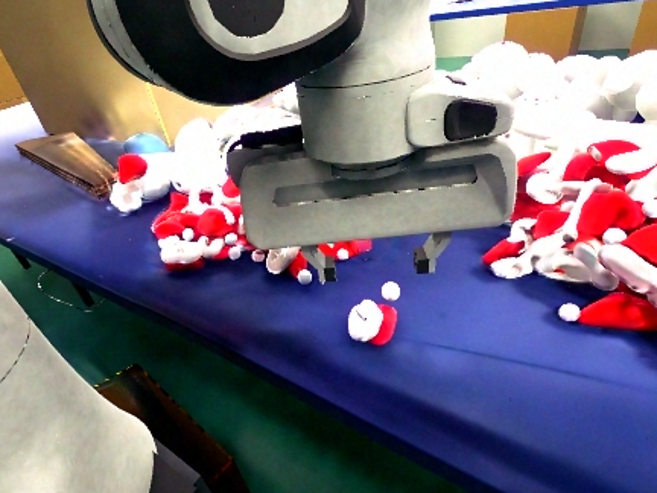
Input: Which of the two, the point at (615, 362) or the white plush toy at (166, 168), is further from the camera?
(a) the point at (615, 362)
(b) the white plush toy at (166, 168)
Output: (b) the white plush toy at (166, 168)
Input: Determine the distance from the white plush toy at (166, 168) to the point at (533, 478).
(a) 68.1 centimeters
(b) 41.3 centimeters
Output: (a) 68.1 centimeters
Input: For this image, determine the depth of the point at (385, 270).
(a) 12.2 centimeters
(b) 43.9 centimeters
(c) 6.4 centimeters
(d) 23.1 centimeters
Output: (b) 43.9 centimeters
Input: How much distance separates the camera from the point at (165, 423)?
(a) 89.5 centimeters
(b) 395.4 centimeters
(c) 42.6 centimeters
(d) 188.1 centimeters
Output: (a) 89.5 centimeters
